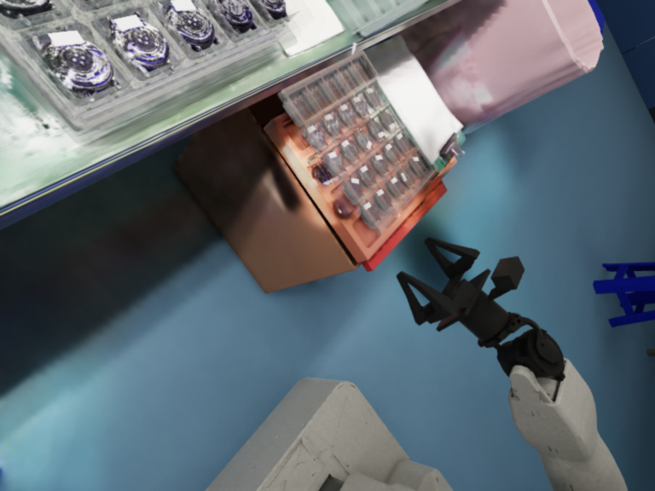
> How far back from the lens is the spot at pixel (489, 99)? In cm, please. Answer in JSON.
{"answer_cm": 166.6}
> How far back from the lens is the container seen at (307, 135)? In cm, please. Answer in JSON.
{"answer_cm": 71.5}
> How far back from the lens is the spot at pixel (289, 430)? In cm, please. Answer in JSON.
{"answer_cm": 88.0}
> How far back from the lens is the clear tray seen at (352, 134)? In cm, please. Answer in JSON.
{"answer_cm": 78.6}
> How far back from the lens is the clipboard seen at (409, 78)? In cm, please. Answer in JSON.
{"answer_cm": 94.4}
